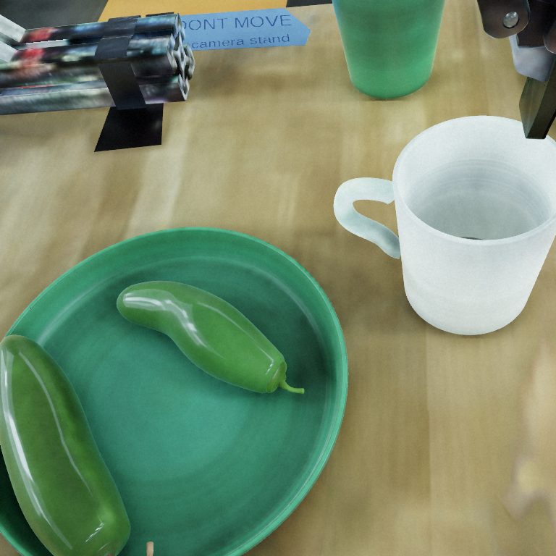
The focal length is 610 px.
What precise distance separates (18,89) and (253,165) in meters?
0.202

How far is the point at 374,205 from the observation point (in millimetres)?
366

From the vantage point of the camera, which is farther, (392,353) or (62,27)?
(62,27)

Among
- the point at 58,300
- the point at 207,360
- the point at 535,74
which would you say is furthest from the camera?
the point at 58,300

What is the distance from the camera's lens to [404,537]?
0.261 m

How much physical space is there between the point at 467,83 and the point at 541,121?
0.211 metres

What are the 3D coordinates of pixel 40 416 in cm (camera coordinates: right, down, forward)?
(-10.8, 6.3, 27.8)

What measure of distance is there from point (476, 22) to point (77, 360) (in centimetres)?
36.0

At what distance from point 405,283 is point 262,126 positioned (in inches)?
6.72

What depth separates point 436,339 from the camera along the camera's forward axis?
31.0 centimetres

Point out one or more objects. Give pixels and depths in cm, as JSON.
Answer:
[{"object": "green vegetable", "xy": [213, 347], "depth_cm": 28.9}, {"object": "white mug", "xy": [491, 178], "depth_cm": 30.0}]

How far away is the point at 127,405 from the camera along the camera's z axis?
1.031 feet

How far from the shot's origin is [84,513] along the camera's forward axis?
0.827 feet

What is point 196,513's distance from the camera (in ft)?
0.910

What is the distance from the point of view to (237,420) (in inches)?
11.78

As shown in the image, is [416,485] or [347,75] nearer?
[416,485]

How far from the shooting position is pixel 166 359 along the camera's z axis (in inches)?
12.82

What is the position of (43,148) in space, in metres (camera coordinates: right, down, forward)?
(-0.171, -0.094, 0.447)
